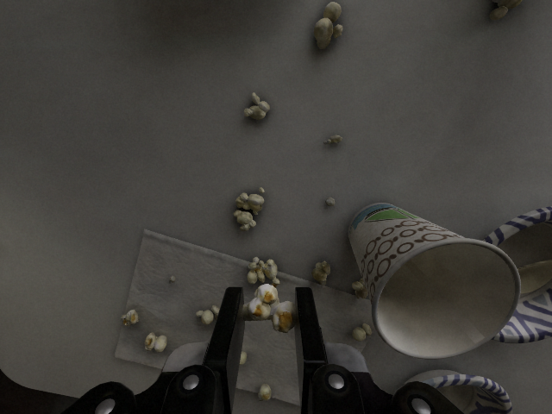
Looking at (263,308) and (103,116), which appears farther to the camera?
(103,116)

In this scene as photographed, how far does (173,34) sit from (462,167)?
0.920 ft

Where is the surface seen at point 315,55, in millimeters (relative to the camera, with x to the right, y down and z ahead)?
(32, -125, 215)

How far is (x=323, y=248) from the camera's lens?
27.4cm

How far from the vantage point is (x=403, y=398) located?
0.202 ft

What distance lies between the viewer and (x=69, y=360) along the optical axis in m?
0.32

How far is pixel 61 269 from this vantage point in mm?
280

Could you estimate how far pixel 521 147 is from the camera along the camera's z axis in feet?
0.79

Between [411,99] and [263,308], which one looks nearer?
[263,308]

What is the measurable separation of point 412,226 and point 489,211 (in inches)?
5.64

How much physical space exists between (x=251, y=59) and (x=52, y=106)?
0.18 metres

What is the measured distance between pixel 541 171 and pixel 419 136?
0.413 feet

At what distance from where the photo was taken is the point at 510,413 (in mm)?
305

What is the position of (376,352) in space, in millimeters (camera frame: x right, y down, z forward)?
(124, 179, 321)

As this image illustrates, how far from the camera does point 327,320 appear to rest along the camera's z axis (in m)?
0.30

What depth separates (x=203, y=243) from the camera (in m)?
0.27

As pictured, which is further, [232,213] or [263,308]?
[232,213]
